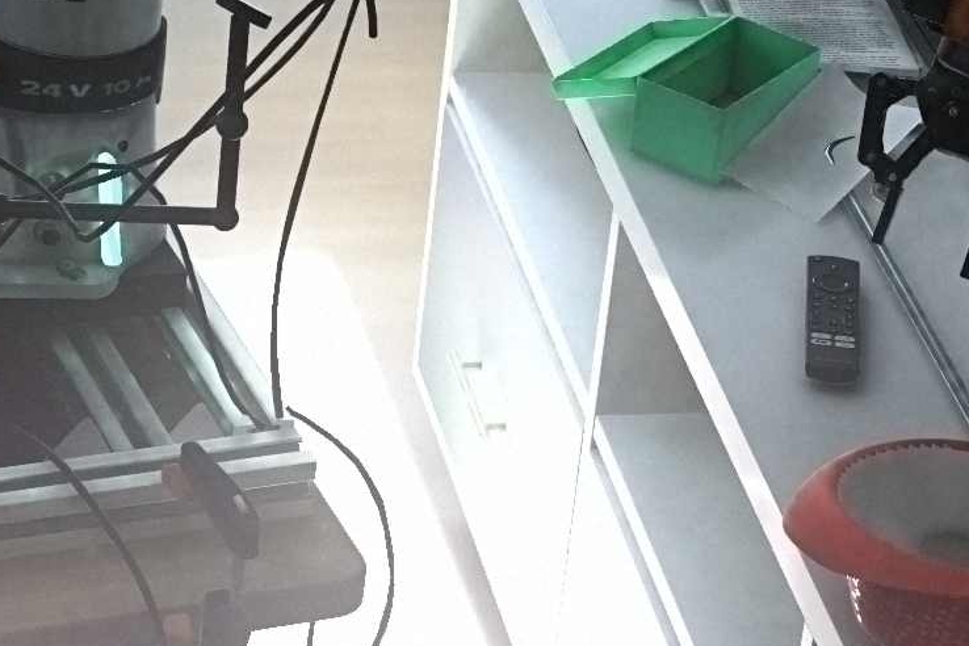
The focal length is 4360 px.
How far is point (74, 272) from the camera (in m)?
2.587
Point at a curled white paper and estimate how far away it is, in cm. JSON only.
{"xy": [789, 139], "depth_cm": 321.4}
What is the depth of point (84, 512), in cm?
248.0
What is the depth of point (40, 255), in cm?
258.7
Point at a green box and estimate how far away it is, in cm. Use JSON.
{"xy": [725, 66], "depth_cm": 328.1}
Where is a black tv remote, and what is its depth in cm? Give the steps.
Position in the image: (825, 360)
Edges: (804, 319), (859, 319)
Apparent size = 859 − 804 = 55 px
Real size ≈ 3.9 cm
Distance = focal length × real size ÷ apparent size = 4360 × 3.9 ÷ 55 = 309.2 cm
